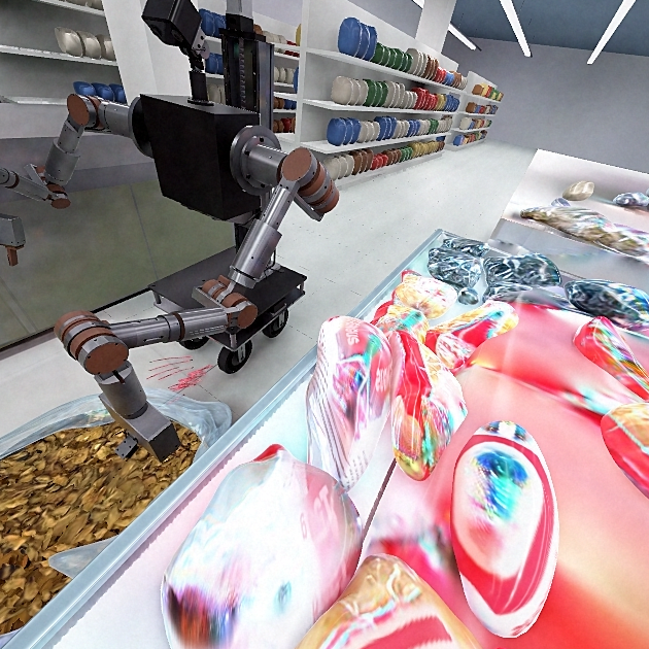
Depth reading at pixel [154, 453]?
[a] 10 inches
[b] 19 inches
[b] 19 inches
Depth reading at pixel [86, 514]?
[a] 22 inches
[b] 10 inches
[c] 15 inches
[a] 22 inches
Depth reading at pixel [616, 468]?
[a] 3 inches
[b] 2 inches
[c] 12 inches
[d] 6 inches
[c] 12 inches
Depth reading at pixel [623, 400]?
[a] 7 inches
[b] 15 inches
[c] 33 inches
[b] 15 inches
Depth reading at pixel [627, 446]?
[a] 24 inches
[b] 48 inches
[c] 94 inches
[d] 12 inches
[d] 12 inches
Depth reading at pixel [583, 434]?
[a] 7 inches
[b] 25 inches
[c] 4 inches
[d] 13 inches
[d] 13 inches
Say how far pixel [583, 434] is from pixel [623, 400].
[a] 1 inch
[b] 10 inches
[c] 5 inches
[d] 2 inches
[c] 5 inches
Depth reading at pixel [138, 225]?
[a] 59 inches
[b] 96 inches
[a] 59 inches
